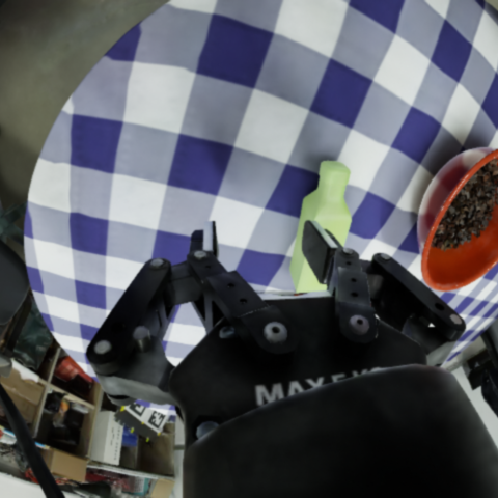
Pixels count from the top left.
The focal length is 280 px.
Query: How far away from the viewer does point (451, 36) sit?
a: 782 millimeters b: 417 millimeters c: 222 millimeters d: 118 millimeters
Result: d
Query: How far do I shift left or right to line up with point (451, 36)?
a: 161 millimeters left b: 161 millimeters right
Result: b
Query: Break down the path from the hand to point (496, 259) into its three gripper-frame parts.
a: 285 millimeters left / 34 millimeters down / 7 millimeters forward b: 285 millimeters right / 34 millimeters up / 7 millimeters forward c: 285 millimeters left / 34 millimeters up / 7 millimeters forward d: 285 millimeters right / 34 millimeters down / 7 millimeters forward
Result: d
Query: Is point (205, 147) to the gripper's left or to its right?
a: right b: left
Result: b
